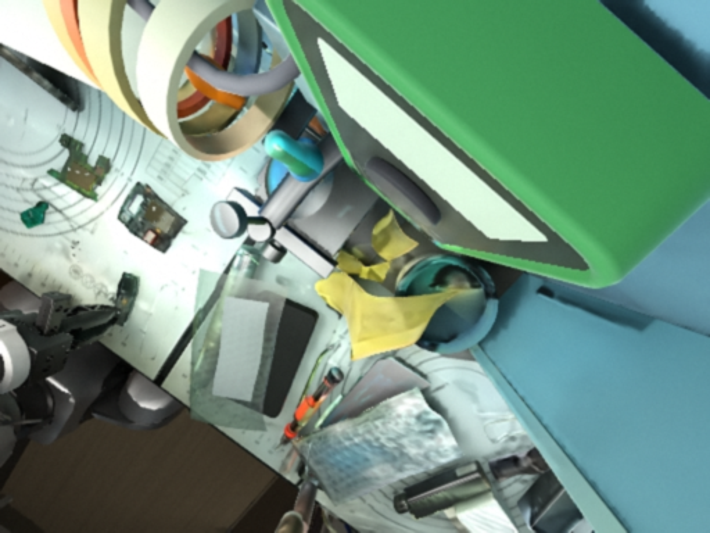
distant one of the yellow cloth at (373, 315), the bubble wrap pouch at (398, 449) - The bubble wrap pouch.
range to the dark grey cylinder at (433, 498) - 30.7 cm.
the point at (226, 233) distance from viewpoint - 14.7 cm.
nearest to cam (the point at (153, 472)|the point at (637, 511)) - The point at (637, 511).
